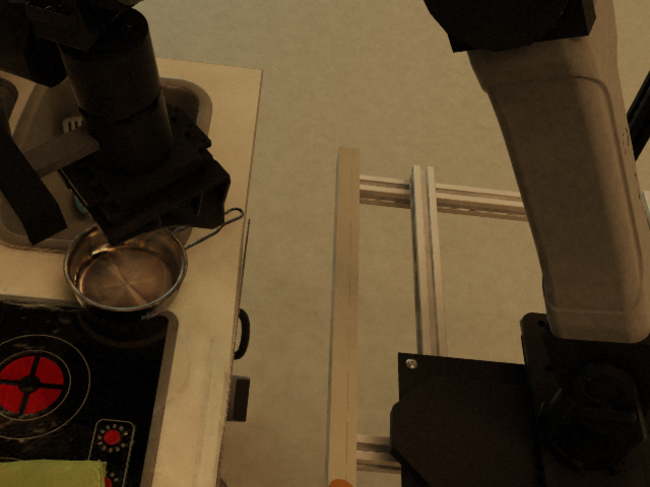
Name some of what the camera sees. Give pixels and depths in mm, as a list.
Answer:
- silver metal pot [112,282]: 706 mm

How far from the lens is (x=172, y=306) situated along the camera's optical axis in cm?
70.5

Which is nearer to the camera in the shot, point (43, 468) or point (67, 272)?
point (43, 468)

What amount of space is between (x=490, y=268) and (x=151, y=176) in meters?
1.181

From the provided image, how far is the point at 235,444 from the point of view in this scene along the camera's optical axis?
1.365 meters

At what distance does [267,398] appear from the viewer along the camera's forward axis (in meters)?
1.426

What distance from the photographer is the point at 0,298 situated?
68.4 cm

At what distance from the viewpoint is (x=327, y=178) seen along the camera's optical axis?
1777 millimetres

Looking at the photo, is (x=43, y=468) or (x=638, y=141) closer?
(x=43, y=468)

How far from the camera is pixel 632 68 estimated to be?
216.4 cm

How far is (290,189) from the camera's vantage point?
68.63 inches

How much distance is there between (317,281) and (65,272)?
94.9cm

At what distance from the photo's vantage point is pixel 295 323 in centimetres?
153.1

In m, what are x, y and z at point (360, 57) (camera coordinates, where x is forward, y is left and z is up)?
(2.054, -0.086, 0.456)

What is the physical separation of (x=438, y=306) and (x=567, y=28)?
1.162 ft

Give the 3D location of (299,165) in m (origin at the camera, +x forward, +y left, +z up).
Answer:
(1.790, 0.055, 0.166)

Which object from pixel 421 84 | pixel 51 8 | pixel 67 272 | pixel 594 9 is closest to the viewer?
pixel 594 9

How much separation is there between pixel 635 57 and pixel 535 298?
908 mm
